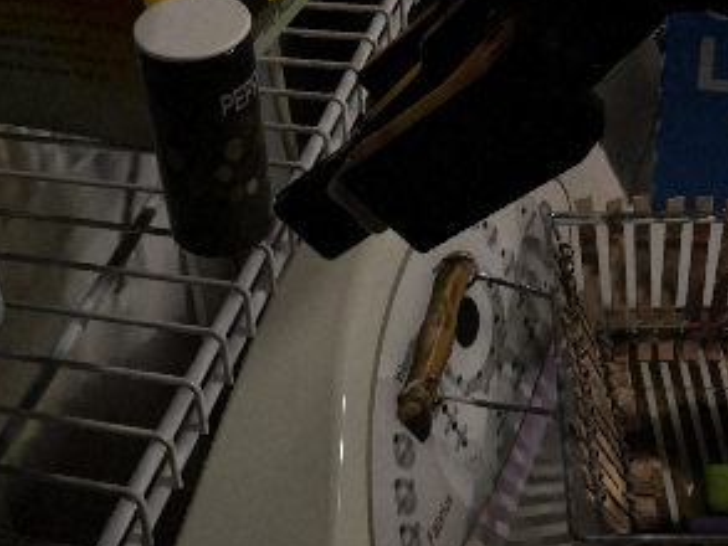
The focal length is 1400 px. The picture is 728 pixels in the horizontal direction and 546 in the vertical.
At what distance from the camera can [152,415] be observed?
4.322 ft

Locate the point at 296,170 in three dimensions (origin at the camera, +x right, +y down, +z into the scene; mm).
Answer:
(-27, -42, 565)

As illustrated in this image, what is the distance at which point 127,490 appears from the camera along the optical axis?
43.7 centimetres

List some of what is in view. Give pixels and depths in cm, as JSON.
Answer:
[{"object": "small black can", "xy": [217, 174], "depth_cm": 49.2}]

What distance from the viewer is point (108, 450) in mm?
1227

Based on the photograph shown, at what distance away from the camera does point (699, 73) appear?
935 millimetres

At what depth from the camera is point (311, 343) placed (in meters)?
0.725

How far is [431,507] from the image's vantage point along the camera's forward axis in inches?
29.13

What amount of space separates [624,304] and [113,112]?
425mm

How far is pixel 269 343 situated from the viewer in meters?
0.734

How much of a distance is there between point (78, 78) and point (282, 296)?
215mm

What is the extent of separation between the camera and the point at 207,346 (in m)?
0.488

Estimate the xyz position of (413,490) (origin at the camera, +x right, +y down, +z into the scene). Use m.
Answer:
(0.026, 0.113, 0.730)
